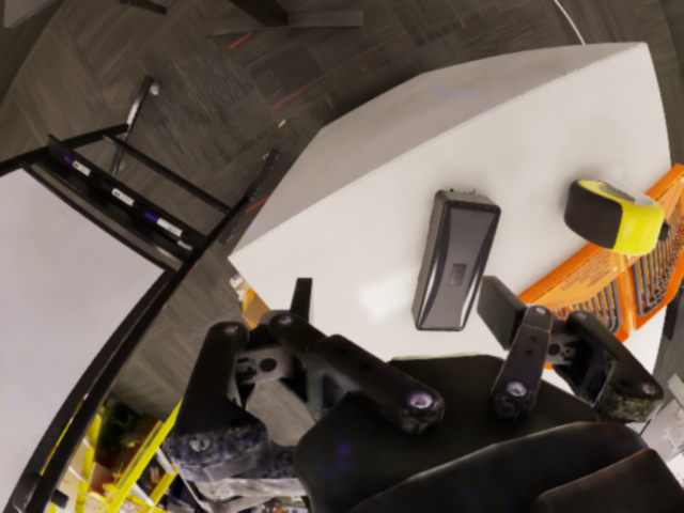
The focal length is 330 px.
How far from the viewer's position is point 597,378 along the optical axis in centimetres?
9.0

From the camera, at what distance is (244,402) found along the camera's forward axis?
101 mm

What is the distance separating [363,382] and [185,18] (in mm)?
1494

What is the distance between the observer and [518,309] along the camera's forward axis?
0.12m

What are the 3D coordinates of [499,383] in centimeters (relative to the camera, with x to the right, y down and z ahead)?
(4.0, 3.2, 7.2)

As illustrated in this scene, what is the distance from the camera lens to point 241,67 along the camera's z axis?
109.9 cm

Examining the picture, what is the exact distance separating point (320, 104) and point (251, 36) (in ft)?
1.30

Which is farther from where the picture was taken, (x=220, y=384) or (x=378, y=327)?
(x=378, y=327)

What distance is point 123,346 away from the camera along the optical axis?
48.8 cm

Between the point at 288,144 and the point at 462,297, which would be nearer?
the point at 462,297

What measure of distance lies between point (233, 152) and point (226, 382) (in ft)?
4.40

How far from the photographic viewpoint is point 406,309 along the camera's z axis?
0.998ft

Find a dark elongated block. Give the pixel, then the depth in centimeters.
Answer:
[455, 294], 26.2 centimeters

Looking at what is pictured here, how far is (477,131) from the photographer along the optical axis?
225mm

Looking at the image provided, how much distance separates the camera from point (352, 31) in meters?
1.03

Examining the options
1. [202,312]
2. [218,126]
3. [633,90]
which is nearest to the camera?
[633,90]

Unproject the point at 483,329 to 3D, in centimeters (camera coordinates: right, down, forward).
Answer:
(14.9, 7.7, 31.7)

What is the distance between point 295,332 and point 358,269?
0.18 m
